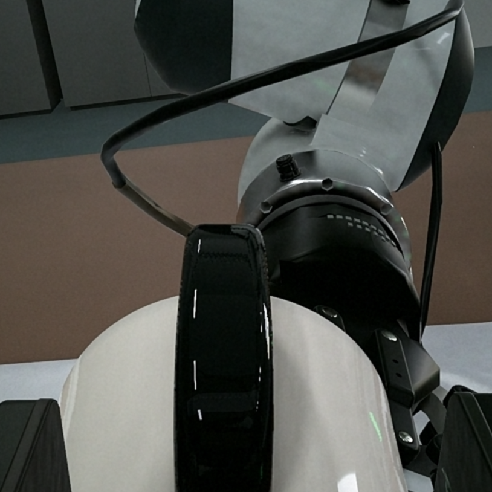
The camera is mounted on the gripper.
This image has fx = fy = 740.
fingertip distance (point (271, 14)) (cm) = 30.6
fingertip distance (point (271, 427)) (cm) = 2.6
